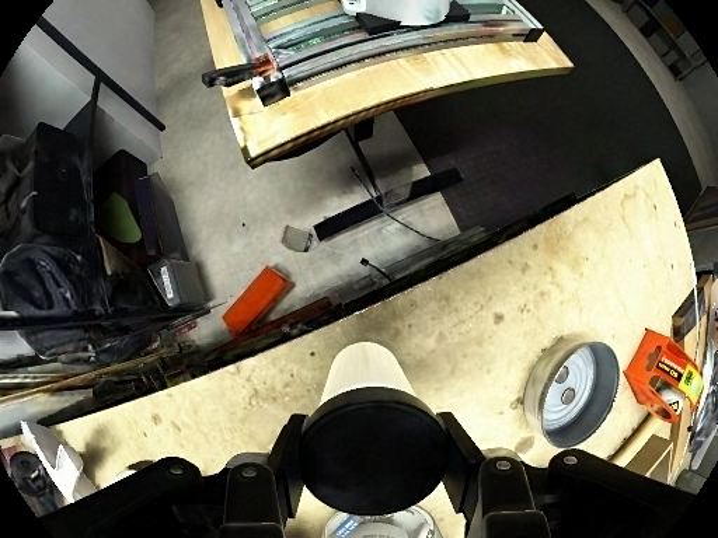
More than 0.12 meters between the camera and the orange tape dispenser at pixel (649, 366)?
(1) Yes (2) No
(1)
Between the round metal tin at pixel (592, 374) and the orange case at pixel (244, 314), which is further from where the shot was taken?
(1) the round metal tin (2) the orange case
(2)
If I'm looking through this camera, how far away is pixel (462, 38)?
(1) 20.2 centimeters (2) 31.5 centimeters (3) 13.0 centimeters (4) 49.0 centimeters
(2)
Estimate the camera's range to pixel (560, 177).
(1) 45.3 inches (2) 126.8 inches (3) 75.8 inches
(1)
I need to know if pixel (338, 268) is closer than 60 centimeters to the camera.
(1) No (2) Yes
(1)
